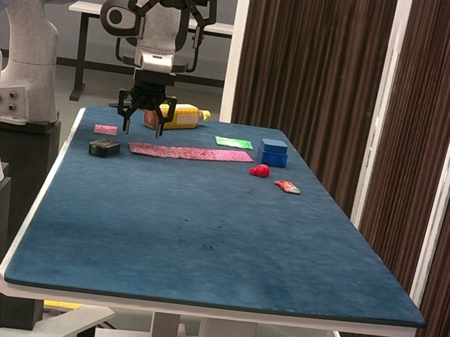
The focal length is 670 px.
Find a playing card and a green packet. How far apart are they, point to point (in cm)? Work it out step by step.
Playing card: pixel (144, 146), depth ~ 160.7 cm
Green packet: pixel (230, 141), depth ~ 179.5 cm
Offset in the image plane ~ 20.9 cm
Depth offset = 179.5 - 160.7 = 18.8 cm
Distance = sqrt(offset in the image plane**2 + depth offset**2) = sqrt(20.9**2 + 18.8**2) = 28.1 cm
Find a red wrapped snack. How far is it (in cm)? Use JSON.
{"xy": [289, 185], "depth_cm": 147.1}
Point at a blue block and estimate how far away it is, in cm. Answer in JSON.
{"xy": [274, 149], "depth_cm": 162.9}
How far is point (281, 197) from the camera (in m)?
1.413
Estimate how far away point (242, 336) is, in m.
1.034
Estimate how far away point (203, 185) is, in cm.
140.3
